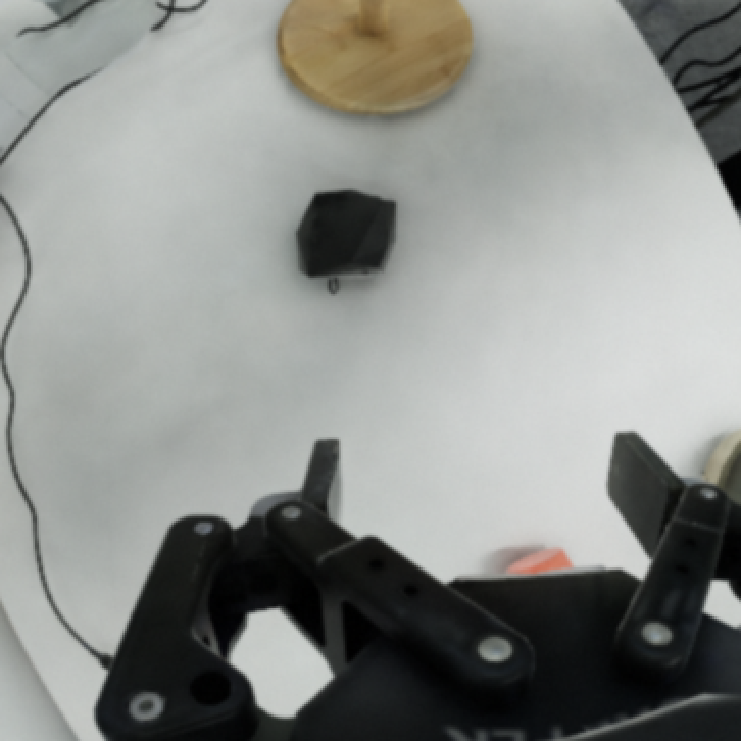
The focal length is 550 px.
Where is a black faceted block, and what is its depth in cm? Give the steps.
Position in the image: (362, 227)
Endpoints: (295, 241), (396, 241)
Apparent size = 396 − 295 = 101 px
Actual size ≈ 6.9 cm
Distance from the camera = focal length × actual size ÷ apparent size = 550 × 6.9 ÷ 101 = 37.6 cm
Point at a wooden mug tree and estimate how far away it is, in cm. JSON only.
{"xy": [376, 66], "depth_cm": 38.6}
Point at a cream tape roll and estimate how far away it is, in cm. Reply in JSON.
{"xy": [729, 450], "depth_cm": 39.0}
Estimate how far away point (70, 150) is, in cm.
40.0
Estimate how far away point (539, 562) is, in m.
0.374
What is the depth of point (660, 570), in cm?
8.4
